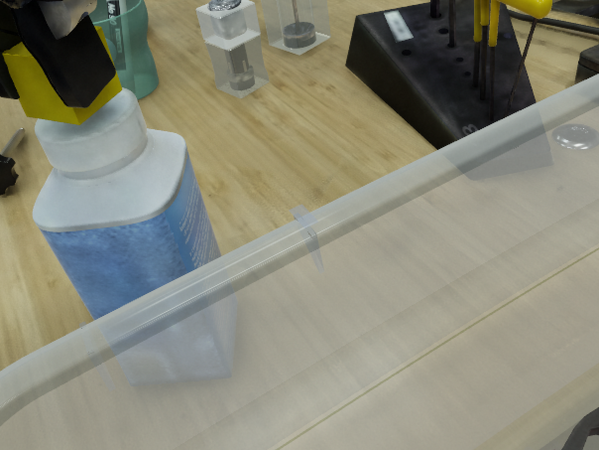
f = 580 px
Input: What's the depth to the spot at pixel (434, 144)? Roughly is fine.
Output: Approx. 41 centimetres
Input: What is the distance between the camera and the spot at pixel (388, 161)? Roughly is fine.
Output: Approx. 41 centimetres
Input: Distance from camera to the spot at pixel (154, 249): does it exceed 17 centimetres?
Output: Yes
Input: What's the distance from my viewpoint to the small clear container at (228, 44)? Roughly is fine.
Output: Approx. 47 centimetres
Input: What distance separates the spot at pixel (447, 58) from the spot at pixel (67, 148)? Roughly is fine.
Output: Approx. 32 centimetres
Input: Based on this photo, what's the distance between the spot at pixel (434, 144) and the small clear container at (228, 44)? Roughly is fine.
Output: Approx. 19 centimetres
